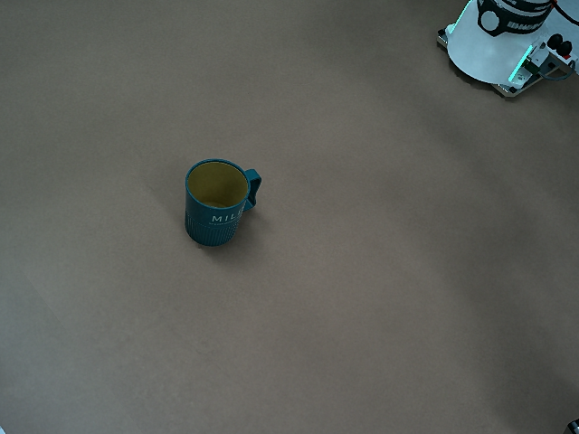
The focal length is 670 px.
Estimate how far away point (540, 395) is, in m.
0.891
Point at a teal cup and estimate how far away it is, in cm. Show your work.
Location: (226, 198)
Opposite edges: (206, 245), (228, 161)
Size in pixels = √((228 - 206)² + (245 - 161)²) = 87 px
True size ≈ 12.0 cm
Distance = focal length × true size / size in pixels = 670 × 12.0 / 87 = 92.4 cm
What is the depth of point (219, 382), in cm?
81.3
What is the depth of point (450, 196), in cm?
107.4
